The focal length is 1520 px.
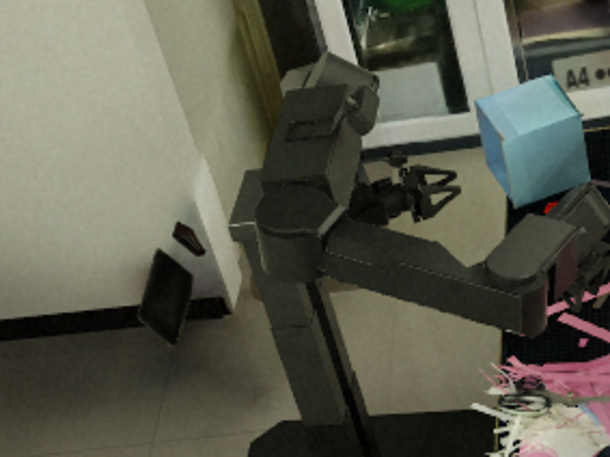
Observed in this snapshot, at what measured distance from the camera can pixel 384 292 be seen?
7.406 ft

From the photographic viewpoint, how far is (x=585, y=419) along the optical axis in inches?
93.79

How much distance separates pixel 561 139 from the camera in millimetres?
2794

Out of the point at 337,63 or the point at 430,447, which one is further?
the point at 430,447

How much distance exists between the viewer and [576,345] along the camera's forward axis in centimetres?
252.5

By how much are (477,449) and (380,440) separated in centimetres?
21.6

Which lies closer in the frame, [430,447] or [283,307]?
[283,307]

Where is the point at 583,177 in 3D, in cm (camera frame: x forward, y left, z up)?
(285.5, -52.1, 9.5)

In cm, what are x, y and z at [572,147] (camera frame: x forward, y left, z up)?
(281.0, -49.3, 14.9)

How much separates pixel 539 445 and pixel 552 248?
358 millimetres

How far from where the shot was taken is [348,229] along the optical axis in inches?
90.25

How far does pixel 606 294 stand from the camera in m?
2.60

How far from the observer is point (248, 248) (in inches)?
101.19

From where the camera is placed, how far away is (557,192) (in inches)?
112.55

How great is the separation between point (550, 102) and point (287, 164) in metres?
0.65

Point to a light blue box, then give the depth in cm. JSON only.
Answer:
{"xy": [514, 130], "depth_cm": 278.4}

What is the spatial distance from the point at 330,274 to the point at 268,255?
105mm
